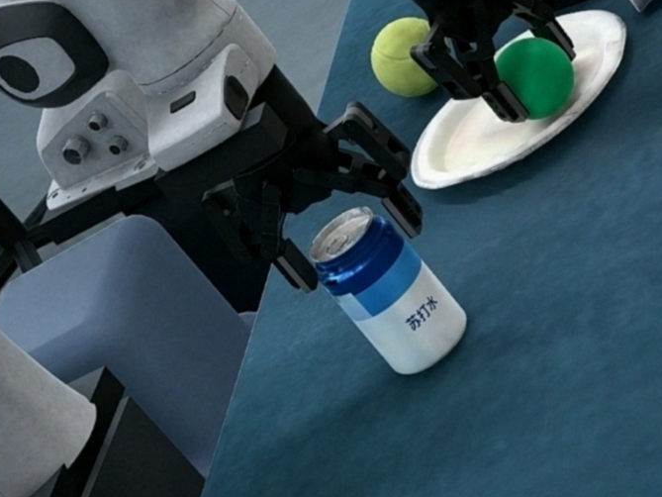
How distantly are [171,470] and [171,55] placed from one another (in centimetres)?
53.6

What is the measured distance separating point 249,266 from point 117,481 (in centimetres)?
46.3

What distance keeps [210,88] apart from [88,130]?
76.9 cm

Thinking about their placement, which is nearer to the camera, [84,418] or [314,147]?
[314,147]

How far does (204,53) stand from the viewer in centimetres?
180.9

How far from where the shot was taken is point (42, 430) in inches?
84.55

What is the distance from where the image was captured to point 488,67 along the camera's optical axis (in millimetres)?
2072

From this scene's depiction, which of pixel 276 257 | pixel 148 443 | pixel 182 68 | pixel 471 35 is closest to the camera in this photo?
pixel 182 68

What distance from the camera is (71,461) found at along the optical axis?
2.15m

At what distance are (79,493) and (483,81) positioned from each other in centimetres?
45.4

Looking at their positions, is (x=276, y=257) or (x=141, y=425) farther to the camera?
(x=141, y=425)

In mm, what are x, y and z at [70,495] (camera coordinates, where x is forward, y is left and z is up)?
(2140, 204, -193)

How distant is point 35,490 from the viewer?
2.14 metres

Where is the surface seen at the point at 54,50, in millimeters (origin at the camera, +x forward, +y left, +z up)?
(1819, 184, 132)

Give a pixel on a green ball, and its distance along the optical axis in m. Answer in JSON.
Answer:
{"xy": [537, 67], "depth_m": 2.083}

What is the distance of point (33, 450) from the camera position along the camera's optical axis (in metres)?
2.14

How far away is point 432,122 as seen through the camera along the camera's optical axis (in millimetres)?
2227

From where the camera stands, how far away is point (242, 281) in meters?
2.61
